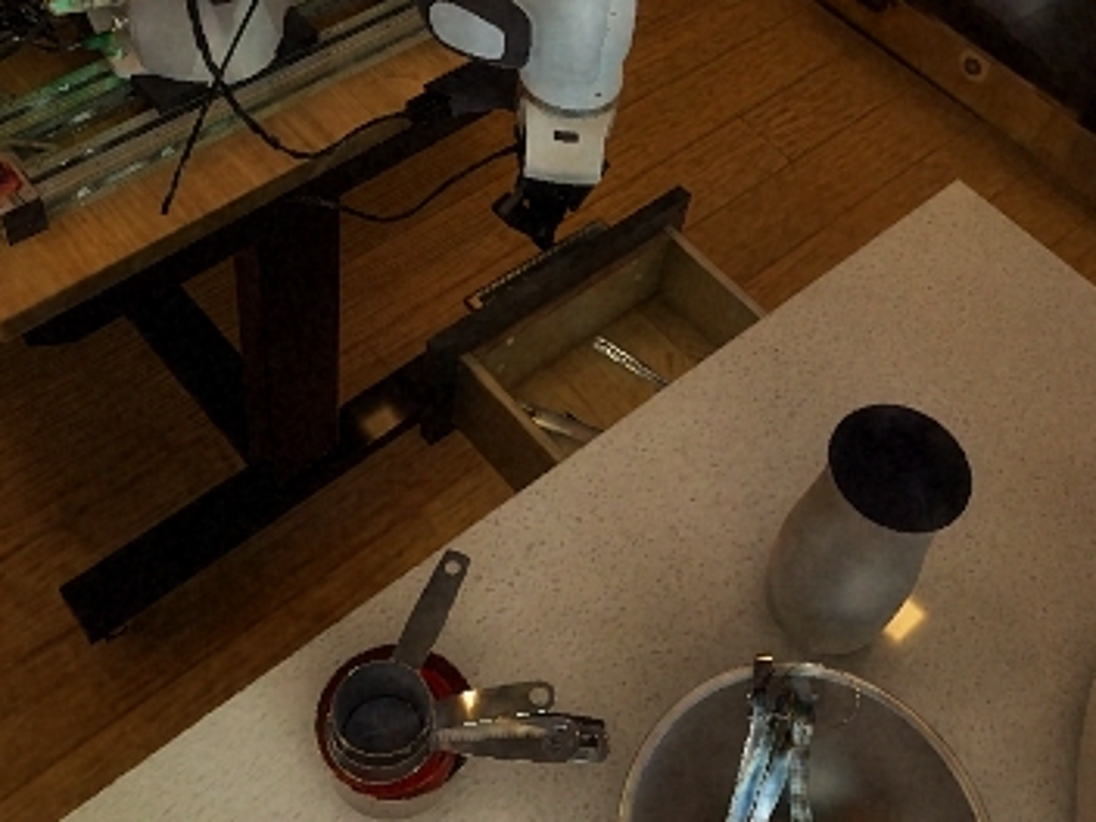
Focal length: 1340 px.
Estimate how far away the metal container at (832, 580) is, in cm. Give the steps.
Real span ≈ 7.6 cm
Edges: (801, 495), (923, 563)
Span in pixels = √((923 − 801)² + (563 − 495)²) = 140 px
Distance = focal length × real span ÷ span in pixels = 1340 × 7.6 ÷ 140 = 72.7 cm
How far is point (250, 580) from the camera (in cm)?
175.2
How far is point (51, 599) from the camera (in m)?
1.700
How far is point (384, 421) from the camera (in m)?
1.789
